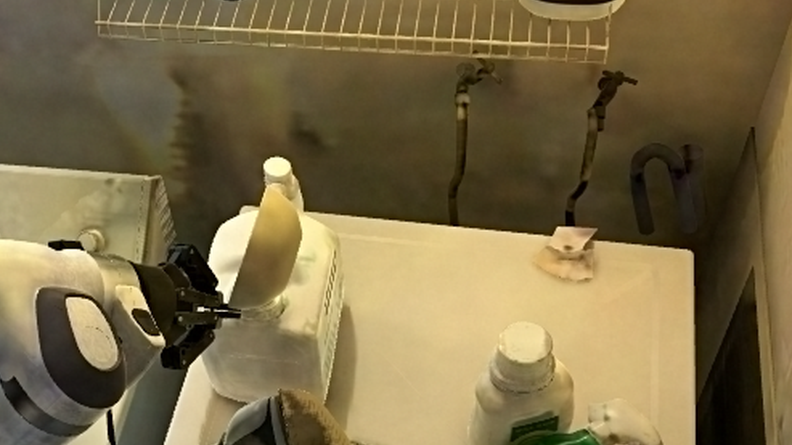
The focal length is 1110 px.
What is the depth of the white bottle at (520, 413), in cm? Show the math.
Real span ≈ 12.4 cm
Opposite edges: (471, 418), (575, 408)
Apparent span = √((575 - 471)² + (418 - 408)²) = 104 px
Distance = focal length · real span / apparent span = 1110 · 12.4 / 104 = 132.3 cm
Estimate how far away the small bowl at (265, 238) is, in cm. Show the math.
Real span ≈ 12.0 cm
Opposite edges: (252, 308), (289, 199)
Apparent span = √((289 - 252)² + (308 - 199)²) = 115 px
Distance = focal length · real span / apparent span = 1110 · 12.0 / 115 = 115.8 cm
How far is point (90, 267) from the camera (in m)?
0.99
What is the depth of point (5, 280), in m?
0.90
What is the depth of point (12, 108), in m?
2.01
